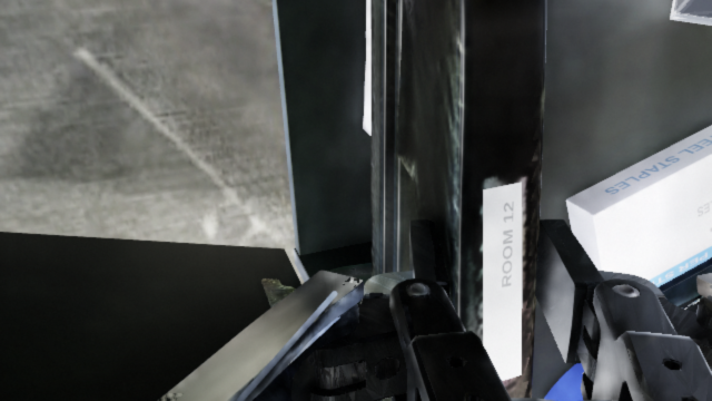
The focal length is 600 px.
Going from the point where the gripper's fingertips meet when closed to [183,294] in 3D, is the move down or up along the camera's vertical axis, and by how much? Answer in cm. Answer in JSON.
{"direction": "down", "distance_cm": 6.8}

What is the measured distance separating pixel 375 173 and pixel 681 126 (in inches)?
6.22

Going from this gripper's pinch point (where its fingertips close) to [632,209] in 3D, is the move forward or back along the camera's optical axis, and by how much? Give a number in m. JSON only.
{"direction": "forward", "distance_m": 0.078}

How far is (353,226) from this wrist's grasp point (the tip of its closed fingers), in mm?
475

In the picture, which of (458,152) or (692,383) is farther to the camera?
(458,152)

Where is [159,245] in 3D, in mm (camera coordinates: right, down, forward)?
(-196, 45, 604)

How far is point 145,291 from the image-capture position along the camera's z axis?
0.518 meters

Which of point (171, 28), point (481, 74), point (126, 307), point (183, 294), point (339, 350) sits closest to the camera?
point (339, 350)

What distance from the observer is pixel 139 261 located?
56.5 centimetres

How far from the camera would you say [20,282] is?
48.9 centimetres

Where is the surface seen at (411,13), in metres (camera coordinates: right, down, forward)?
(0.015, -0.050, 0.162)

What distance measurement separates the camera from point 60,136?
640mm

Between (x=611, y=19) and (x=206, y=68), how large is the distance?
50.8 centimetres

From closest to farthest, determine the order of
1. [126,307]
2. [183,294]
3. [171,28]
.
1. [126,307]
2. [183,294]
3. [171,28]

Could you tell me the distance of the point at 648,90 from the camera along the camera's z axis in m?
0.251

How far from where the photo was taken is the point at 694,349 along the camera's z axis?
0.097m

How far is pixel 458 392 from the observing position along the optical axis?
0.088 m

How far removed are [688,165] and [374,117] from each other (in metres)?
0.148

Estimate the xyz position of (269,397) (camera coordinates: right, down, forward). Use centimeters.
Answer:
(-1.4, 3.2, 9.8)

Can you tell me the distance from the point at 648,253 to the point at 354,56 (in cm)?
37.4

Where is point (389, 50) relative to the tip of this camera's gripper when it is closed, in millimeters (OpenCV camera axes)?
(-26, -57, 2)

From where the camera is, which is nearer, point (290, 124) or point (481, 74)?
point (481, 74)

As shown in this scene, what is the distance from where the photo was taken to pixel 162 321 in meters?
0.481

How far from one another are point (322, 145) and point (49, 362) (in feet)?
0.999

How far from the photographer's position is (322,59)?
1.855 ft

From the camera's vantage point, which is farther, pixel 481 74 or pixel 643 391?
pixel 481 74

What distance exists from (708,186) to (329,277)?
0.678 feet
